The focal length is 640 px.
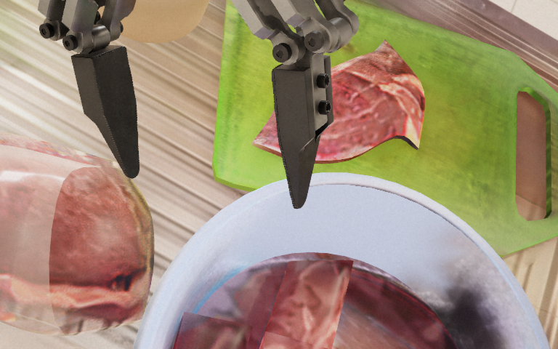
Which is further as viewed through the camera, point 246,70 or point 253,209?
point 246,70

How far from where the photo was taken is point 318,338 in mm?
372

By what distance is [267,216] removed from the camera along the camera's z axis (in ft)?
1.204

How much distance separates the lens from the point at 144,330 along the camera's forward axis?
306 millimetres

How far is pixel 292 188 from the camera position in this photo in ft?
0.807

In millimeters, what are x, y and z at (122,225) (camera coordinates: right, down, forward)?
(-96, 32, 392)

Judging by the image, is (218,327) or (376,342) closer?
(218,327)

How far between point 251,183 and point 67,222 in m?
0.129

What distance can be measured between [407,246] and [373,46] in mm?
194

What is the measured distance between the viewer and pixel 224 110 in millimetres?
466

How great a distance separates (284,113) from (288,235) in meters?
0.188

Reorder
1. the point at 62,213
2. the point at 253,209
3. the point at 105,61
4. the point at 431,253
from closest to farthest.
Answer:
1. the point at 105,61
2. the point at 253,209
3. the point at 62,213
4. the point at 431,253

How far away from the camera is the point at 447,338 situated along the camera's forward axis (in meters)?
0.420

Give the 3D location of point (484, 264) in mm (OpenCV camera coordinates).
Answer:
(124, 54, 384)

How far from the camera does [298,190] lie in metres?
0.246

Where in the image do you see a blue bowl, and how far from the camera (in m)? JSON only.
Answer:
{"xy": [415, 258], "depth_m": 0.413}

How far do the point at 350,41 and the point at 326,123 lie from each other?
0.302 metres

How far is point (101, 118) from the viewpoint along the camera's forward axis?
0.913ft
